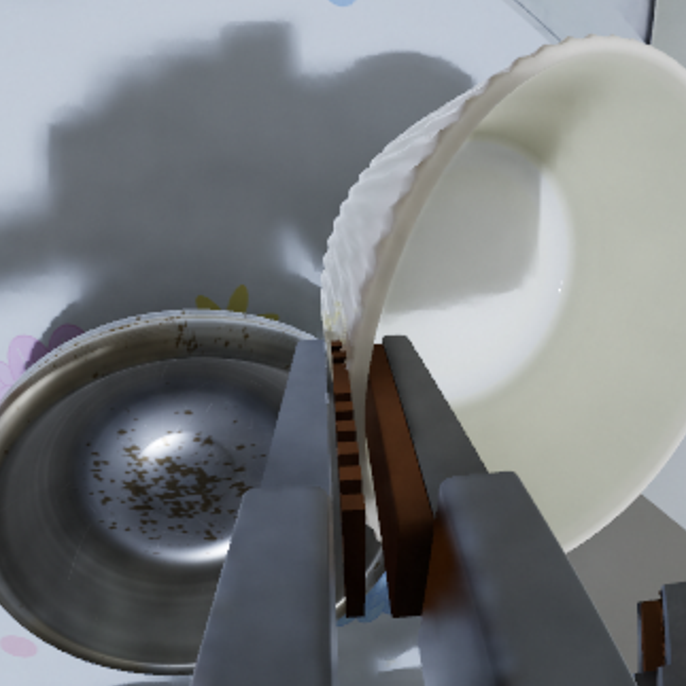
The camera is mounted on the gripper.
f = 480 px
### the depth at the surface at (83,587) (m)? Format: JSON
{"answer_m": 0.185}

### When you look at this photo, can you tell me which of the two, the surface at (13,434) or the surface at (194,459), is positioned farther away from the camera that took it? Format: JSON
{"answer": "surface at (194,459)"}

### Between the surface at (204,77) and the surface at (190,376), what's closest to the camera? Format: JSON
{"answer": "surface at (204,77)"}

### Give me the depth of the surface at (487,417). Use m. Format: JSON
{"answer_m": 0.138}

